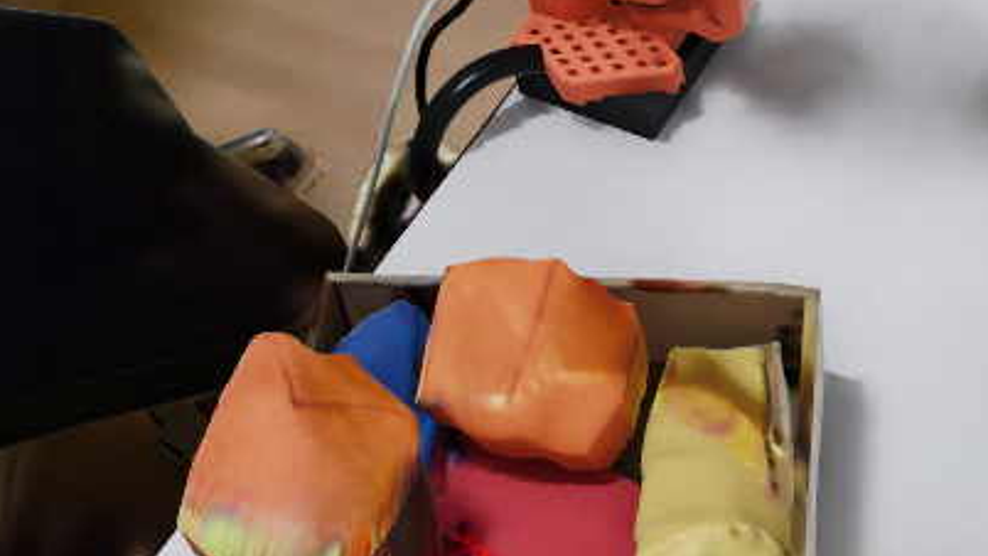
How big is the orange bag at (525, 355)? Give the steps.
True size ≈ 9.4 cm
Edge pixels: (428, 336), (646, 380)
Size in pixels = sqrt((646 - 428)^2 + (380 - 336)^2) = 222 px
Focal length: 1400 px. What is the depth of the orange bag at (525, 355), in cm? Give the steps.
Depth = focal length * true size / size in pixels = 1400 * 9.4 / 222 = 59.3 cm
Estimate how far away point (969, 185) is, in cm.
63.0
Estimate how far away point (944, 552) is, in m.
0.55
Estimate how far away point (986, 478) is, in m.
0.56
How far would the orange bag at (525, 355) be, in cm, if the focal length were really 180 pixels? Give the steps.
Depth = focal length * true size / size in pixels = 180 * 9.4 / 222 = 7.6 cm
